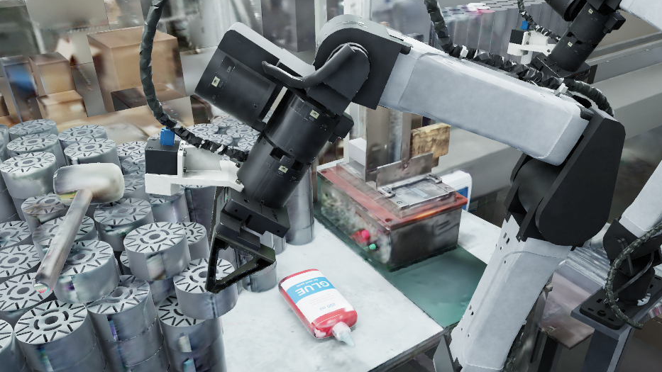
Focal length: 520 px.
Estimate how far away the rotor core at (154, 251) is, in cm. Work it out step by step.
Real size ≈ 7.3 cm
Edges: (127, 257), (187, 245)
Size in pixels = √((187 − 127)² + (257 − 245)²) = 61 px
Depth = focal length × real size ÷ size in pixels = 520 × 7.3 ÷ 61 = 62.2 cm
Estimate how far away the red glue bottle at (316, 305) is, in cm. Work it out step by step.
Real size ≈ 8.8 cm
Edges: (300, 320), (336, 289)
Size in pixels = √((336 − 300)² + (320 − 289)²) = 48 px
Depth = focal length × real size ÷ size in pixels = 520 × 8.8 ÷ 48 = 95.3 cm
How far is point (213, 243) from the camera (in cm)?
46.9
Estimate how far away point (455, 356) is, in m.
0.626
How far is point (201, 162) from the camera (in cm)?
49.4
